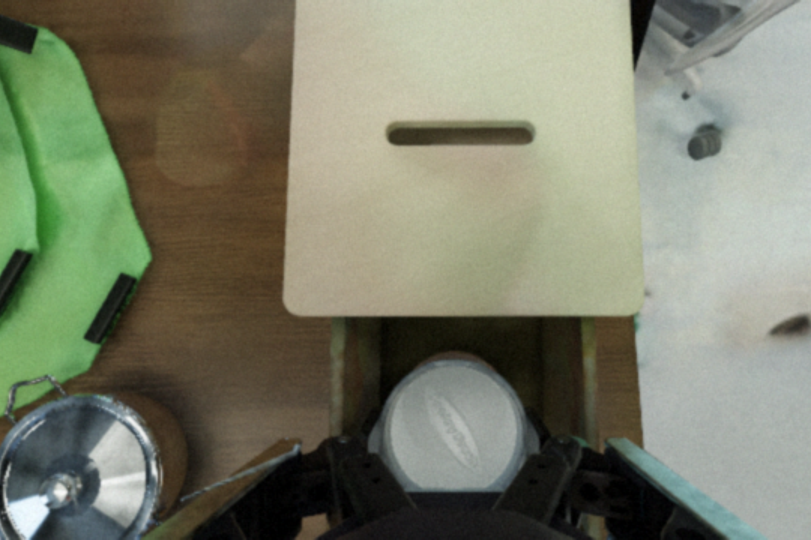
(1) Looking down the gripper's axis, how far ahead of the tips is the silver lid at (50,470)?
Solution: 34 millimetres
(2) Say whether the arm needs to shift left or right to align with the silver lid at (50,470).
Solution: left
(3) distance from camera to the pot at (174,464)?
Solution: 239 millimetres
